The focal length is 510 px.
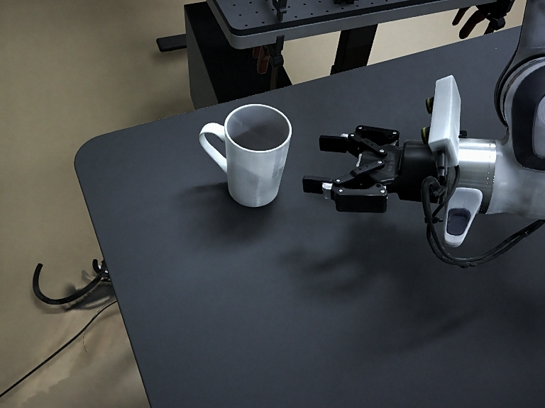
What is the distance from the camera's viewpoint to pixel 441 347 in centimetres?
62.2

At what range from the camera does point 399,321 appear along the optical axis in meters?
0.64

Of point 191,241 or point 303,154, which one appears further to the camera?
point 303,154

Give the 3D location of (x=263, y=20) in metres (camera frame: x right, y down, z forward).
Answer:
(-0.015, -0.315, 0.883)

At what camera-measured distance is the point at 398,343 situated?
0.62 metres

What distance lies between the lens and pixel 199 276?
2.148ft

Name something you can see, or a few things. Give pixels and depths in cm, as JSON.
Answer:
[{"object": "white mug", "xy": [255, 161], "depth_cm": 63.4}]

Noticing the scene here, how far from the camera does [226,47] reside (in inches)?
56.96

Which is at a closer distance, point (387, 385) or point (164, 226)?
point (387, 385)

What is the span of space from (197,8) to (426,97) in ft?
3.01

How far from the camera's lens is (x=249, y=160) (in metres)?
0.63

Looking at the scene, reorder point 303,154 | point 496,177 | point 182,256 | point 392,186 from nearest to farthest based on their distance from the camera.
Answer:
point 496,177 < point 392,186 < point 182,256 < point 303,154

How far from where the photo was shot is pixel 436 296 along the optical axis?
663mm

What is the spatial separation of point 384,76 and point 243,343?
54.6cm

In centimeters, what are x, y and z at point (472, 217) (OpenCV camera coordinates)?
(22.5, 1.6, 57.9)

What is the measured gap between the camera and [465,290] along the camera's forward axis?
0.67 meters

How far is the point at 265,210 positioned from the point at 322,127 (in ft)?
0.62

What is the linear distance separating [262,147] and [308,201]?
0.332 feet
